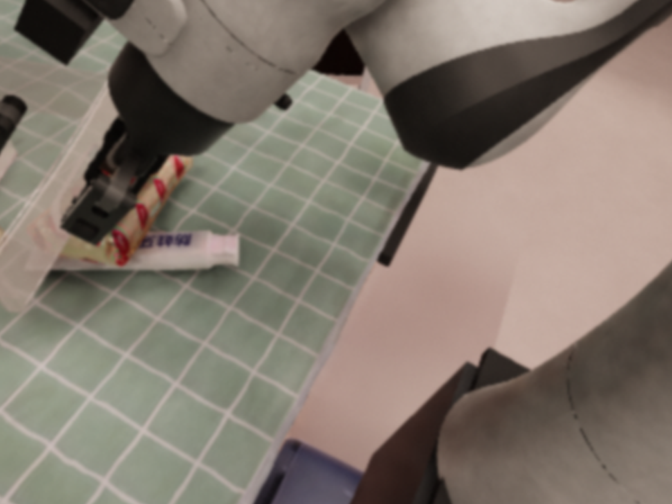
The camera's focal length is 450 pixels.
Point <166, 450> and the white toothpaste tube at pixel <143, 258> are 164 millimetres apart.
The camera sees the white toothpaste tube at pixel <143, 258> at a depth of 386 millimetres.
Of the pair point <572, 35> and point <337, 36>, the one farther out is point <337, 36>.
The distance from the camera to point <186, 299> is 390 millimetres.
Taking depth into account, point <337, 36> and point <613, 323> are 1442 millimetres apart.
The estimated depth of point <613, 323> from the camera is 227 millimetres.
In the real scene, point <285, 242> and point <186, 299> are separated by 115 millimetres, point to point.
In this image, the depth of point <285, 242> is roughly 450 millimetres.
